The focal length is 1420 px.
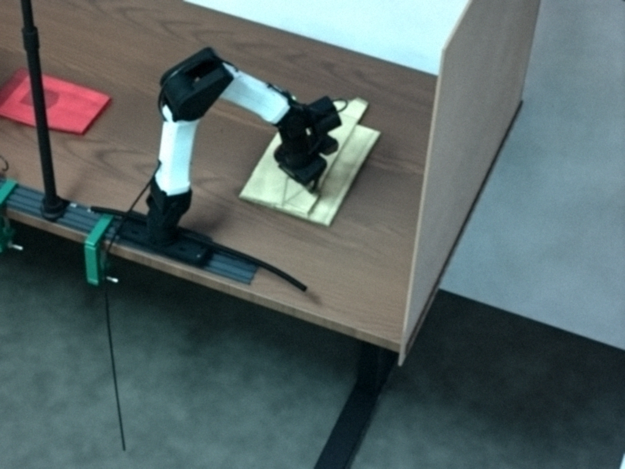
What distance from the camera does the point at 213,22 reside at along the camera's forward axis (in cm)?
346.9

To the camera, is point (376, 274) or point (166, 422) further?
point (166, 422)

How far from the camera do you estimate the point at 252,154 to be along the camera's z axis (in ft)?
10.376

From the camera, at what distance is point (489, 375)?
3697 mm

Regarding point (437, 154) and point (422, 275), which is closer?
point (437, 154)

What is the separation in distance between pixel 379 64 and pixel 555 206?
1.870 ft

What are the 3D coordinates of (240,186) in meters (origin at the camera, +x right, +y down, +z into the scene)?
(-0.157, -0.105, 3.092)

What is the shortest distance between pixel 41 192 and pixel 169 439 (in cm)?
80.5

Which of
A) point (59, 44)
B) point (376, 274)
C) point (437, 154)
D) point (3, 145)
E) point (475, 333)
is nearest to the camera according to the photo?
point (437, 154)

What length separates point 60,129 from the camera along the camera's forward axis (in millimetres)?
3173

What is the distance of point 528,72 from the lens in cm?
325.9

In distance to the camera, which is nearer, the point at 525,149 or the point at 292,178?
the point at 292,178

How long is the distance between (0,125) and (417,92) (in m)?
0.961

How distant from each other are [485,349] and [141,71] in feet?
3.869

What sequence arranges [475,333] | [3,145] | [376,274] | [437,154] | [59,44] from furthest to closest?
1. [475,333]
2. [59,44]
3. [3,145]
4. [376,274]
5. [437,154]

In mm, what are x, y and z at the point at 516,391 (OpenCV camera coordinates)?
(527, 407, 3665)

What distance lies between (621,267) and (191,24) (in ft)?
4.044

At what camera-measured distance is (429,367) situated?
370.6 cm

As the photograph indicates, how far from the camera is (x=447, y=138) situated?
251.9cm

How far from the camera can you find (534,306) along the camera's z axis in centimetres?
379.5

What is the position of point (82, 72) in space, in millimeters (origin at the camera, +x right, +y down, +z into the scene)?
(-541, -380, 3326)

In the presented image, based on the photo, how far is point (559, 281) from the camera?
3691 millimetres

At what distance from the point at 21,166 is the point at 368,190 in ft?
2.505
